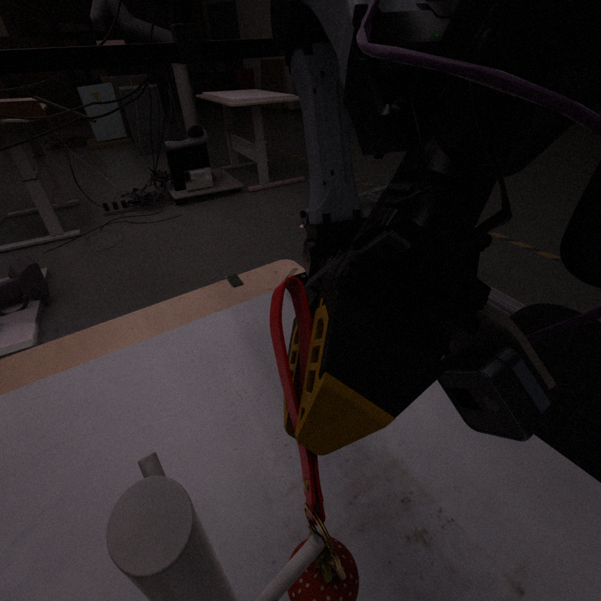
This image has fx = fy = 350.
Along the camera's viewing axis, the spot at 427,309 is 159 mm out.
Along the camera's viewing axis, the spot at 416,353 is 151 mm out.
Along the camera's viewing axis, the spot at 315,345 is 158 mm out.
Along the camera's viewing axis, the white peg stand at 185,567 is 86 mm out.
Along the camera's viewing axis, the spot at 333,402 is 141 mm out.
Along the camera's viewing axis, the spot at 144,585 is 83 mm out.
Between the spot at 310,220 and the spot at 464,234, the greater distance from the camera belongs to the spot at 310,220.
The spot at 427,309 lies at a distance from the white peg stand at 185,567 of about 128 mm.
